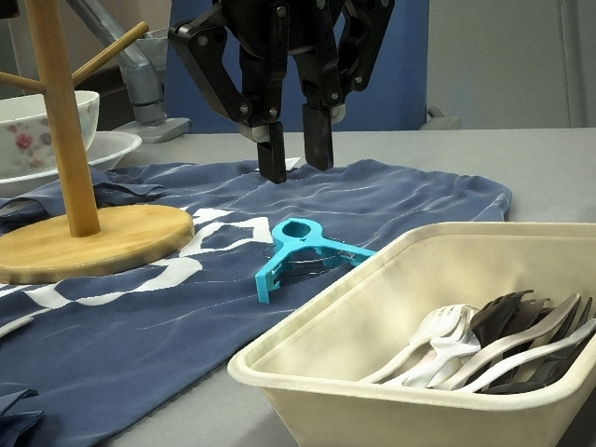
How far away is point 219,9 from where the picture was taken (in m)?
0.59

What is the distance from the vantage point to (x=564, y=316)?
544 millimetres

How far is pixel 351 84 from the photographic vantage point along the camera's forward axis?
644 millimetres

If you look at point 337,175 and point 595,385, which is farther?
point 337,175

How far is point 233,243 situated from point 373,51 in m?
0.23

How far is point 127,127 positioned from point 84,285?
0.61m

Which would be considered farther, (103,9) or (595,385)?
(103,9)

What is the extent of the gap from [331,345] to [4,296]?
0.29 metres

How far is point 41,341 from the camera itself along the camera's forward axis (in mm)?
673

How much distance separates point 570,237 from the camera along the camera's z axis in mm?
594

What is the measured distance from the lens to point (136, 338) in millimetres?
654

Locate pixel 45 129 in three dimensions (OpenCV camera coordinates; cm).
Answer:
(-24.3, -9.0, 106.9)

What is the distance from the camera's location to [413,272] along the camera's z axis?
2.004 feet

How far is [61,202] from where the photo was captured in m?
0.95

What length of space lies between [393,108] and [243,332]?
101.4 centimetres

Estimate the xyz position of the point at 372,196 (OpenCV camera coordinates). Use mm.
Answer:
(61, -22, 897)

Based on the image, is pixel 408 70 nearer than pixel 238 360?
No
